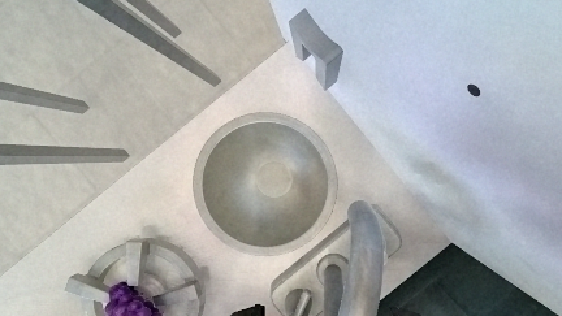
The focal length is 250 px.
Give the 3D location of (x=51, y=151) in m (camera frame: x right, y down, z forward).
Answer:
(-0.486, -0.014, 0.680)

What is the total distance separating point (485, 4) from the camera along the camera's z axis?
0.049 m

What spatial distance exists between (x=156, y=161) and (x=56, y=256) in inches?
6.16

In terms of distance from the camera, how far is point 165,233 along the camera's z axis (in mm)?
318

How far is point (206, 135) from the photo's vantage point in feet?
1.011

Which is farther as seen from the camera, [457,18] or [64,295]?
[64,295]

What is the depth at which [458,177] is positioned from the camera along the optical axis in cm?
12.2

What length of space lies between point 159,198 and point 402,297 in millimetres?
345

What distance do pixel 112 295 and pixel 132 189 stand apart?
10.8 centimetres

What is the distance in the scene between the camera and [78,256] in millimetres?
338

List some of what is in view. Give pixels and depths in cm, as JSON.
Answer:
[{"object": "tap handle", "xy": [293, 314], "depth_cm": 23.5}, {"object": "sink bowl", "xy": [236, 178], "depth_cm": 34.9}]

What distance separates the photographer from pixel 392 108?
0.142 meters

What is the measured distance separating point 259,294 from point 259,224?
0.080 metres

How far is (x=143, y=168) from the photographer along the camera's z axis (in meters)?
0.322

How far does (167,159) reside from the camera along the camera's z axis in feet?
1.040

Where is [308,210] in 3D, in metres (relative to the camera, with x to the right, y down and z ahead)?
(0.042, 0.065, 0.315)

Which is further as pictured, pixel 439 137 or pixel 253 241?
pixel 253 241

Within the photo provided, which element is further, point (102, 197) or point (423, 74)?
point (102, 197)
